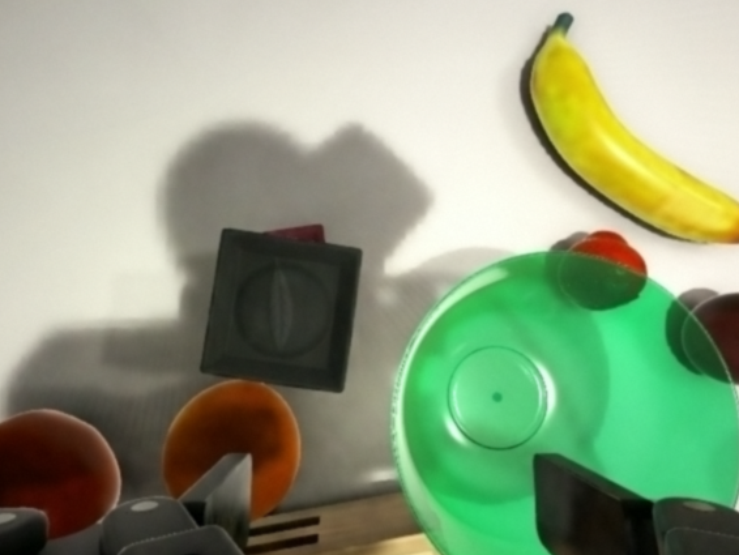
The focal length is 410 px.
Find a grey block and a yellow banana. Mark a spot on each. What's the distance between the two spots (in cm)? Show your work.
Grey block: at (274, 297), depth: about 15.5 cm
Yellow banana: at (609, 170), depth: about 24.6 cm
Difference in the image plane: about 20.0 cm
Depth difference = 24.6 - 15.5 = 9.1 cm
Total distance = sqrt(difference in the image plane^2 + depth difference^2) = sqrt(20.0^2 + 9.1^2) = 22.0 cm
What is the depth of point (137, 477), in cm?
24.9
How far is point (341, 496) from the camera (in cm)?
24.9
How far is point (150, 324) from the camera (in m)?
0.260
